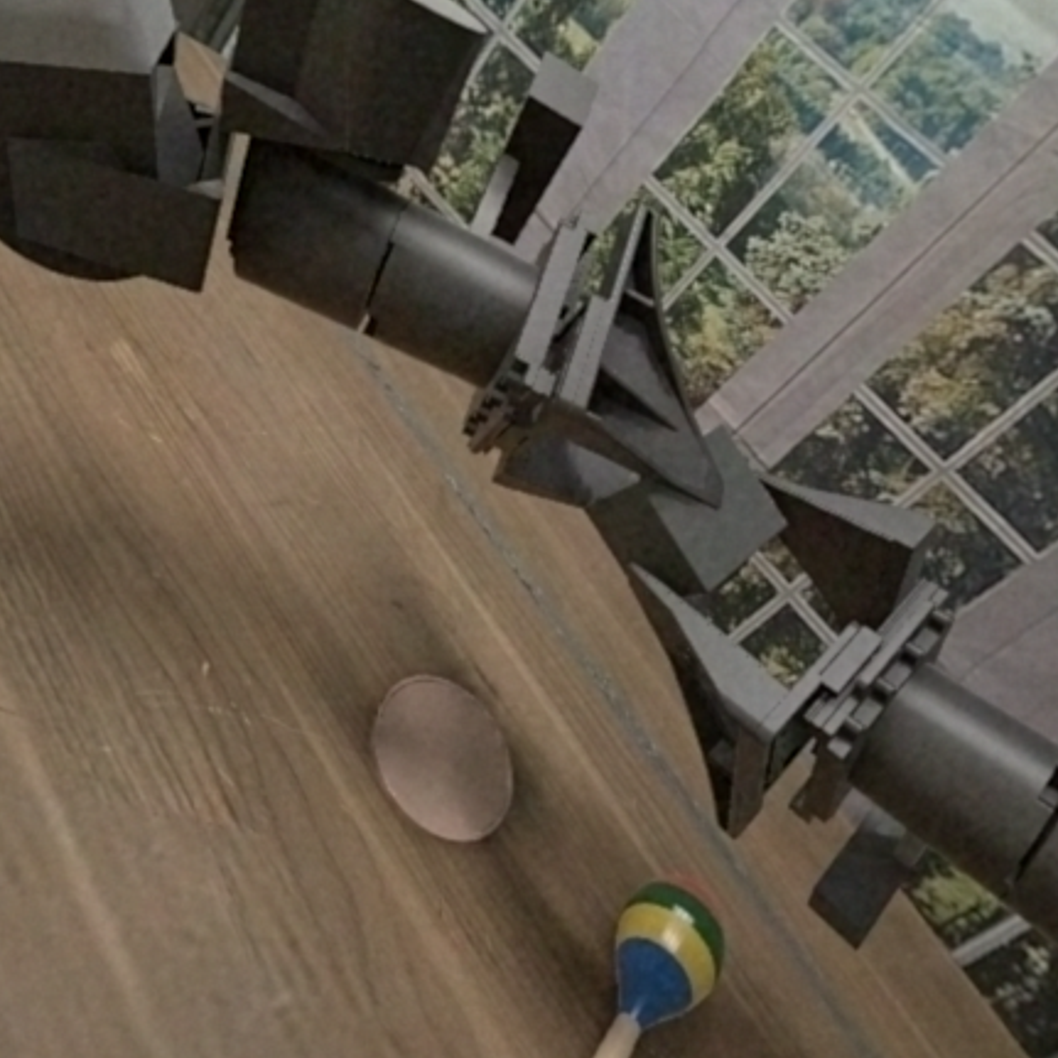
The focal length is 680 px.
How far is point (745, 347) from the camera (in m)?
0.732
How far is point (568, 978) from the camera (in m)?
0.343
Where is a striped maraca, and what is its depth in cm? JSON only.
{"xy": [666, 926], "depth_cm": 34.8}
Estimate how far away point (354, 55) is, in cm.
20.5
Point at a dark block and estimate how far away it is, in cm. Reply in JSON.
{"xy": [639, 529], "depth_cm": 27.9}
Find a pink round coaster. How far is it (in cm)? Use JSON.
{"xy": [428, 757], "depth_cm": 36.6}
